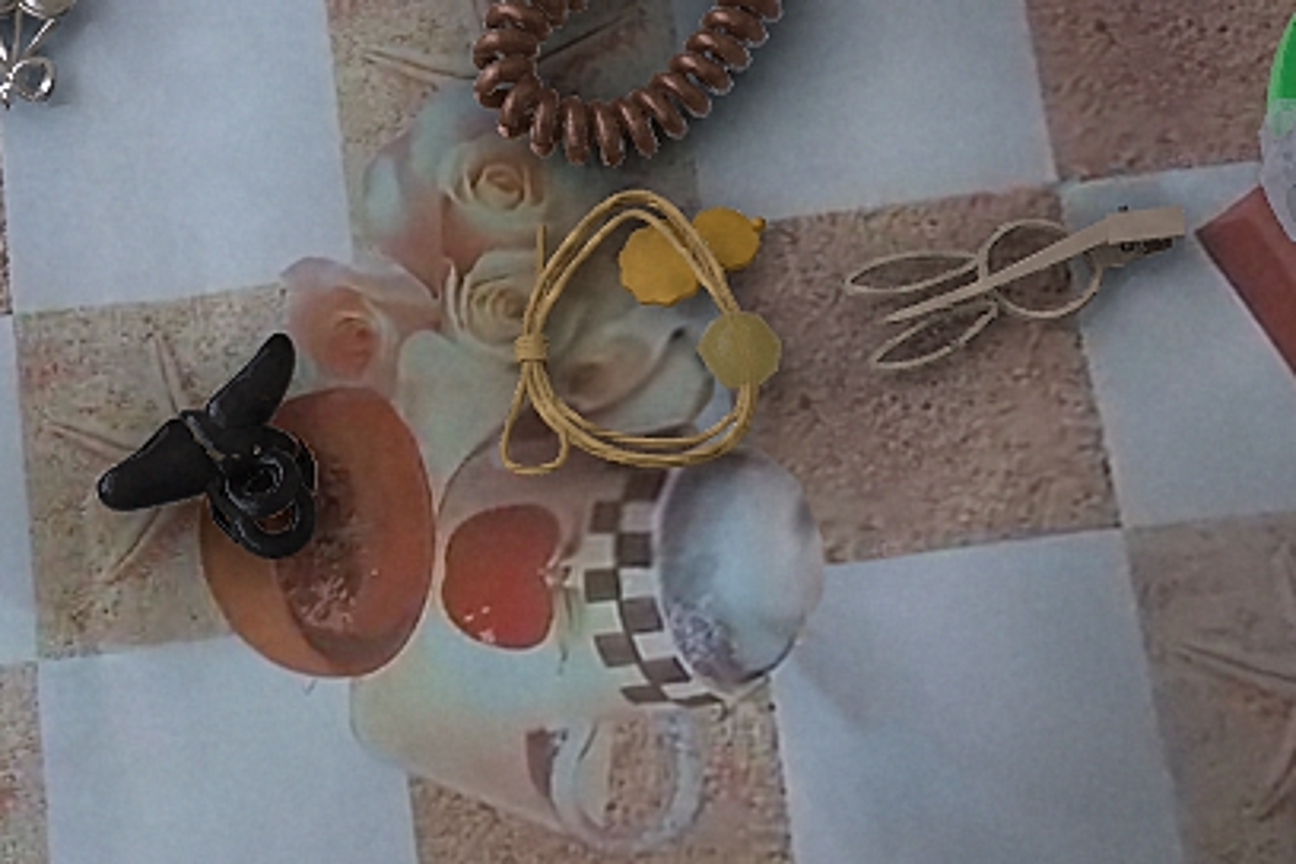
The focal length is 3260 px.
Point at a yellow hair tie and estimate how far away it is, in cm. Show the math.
Position in the image: (703, 255)
Opposite edges: (524, 322), (778, 362)
Span in pixels = sqrt((778 - 524)**2 + (362 - 322)**2) = 257 px
Real span ~ 4.8 cm
Distance from the camera = focal length * real span / span in pixels = 3260 * 4.8 / 257 = 60.9 cm
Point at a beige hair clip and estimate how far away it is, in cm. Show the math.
Position in the image: (1157, 227)
Opposite edges: (880, 319), (1184, 218)
Span in pixels = sqrt((1184 - 880)**2 + (319 - 218)**2) = 320 px
Real span ~ 5.7 cm
Distance from the camera = focal length * real span / span in pixels = 3260 * 5.7 / 320 = 58.1 cm
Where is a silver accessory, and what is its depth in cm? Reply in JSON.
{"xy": [58, 7], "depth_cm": 62.5}
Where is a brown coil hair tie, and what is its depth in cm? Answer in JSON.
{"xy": [541, 122], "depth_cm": 59.6}
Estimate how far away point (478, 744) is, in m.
0.576
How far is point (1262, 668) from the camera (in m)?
0.569
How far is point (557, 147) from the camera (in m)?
0.611
